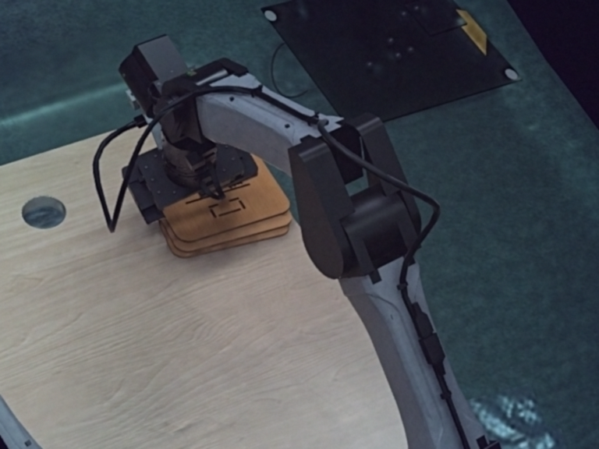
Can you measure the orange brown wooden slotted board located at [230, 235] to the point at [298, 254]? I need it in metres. 0.08
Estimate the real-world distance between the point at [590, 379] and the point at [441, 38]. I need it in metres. 0.78
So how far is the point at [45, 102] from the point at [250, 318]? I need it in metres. 1.25
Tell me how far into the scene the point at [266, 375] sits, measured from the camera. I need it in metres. 1.92
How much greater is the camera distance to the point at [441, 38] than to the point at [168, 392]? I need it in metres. 1.42
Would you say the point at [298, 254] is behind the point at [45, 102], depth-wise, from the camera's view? nope
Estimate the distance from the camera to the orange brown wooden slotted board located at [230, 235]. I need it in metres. 2.03
